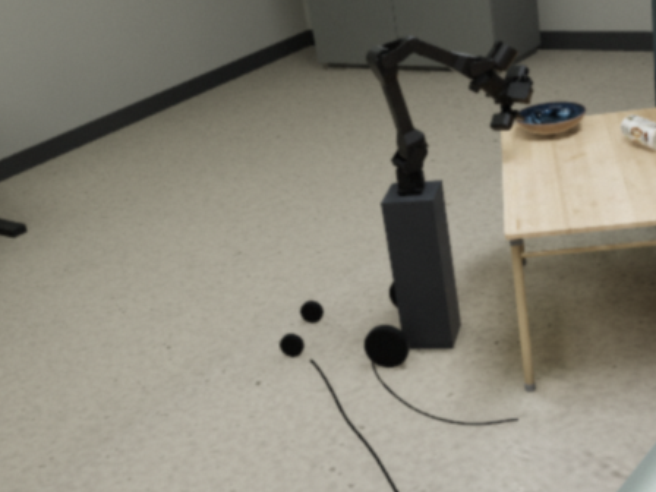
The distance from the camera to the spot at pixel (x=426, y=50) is 2.64 m.
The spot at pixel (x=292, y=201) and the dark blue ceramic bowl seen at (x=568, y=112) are 1.40 m apart.
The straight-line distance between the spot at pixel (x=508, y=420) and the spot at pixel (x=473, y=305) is 0.63 m.
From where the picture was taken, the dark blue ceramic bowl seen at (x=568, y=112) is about 3.07 m away.
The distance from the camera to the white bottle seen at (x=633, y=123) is 2.79 m.
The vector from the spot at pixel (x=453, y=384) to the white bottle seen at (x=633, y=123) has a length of 0.85 m.
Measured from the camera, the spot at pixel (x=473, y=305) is 3.09 m away.
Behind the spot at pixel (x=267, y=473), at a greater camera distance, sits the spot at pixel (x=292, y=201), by 1.66 m.
